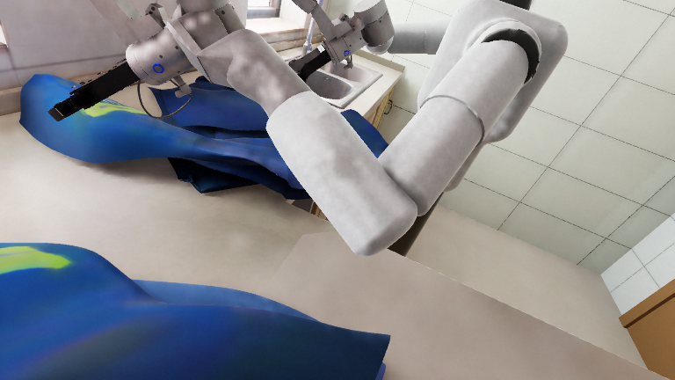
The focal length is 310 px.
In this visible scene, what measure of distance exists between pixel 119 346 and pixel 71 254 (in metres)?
0.183

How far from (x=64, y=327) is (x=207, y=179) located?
0.383 meters

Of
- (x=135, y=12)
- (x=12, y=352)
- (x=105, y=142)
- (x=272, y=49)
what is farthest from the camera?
(x=105, y=142)

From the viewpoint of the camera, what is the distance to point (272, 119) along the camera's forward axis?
1.137 ft

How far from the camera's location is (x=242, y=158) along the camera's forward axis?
0.568m

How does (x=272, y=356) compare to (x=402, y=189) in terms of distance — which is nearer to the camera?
(x=272, y=356)

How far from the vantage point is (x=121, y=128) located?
0.564 meters

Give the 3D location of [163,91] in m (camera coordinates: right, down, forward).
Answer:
(-0.480, -0.271, 0.852)

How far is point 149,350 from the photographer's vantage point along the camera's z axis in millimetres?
260

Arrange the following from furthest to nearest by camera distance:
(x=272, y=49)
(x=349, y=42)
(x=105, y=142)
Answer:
(x=349, y=42), (x=105, y=142), (x=272, y=49)

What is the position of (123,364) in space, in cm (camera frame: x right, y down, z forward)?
(-17.4, 14.2, 25.1)

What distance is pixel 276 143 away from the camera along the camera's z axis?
35.3 centimetres

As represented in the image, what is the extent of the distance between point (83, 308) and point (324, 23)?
60.4 centimetres

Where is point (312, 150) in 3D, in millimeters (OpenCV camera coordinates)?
(-26, -41, 320)

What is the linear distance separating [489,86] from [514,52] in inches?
2.69

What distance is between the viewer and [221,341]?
27.4cm

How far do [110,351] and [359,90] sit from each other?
1354 millimetres

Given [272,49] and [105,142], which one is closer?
[272,49]

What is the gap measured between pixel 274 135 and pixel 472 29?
398 millimetres

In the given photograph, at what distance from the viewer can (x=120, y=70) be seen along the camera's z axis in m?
0.413

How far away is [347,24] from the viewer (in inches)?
25.20

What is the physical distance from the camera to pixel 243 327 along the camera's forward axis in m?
0.289

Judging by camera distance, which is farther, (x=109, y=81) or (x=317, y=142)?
(x=109, y=81)
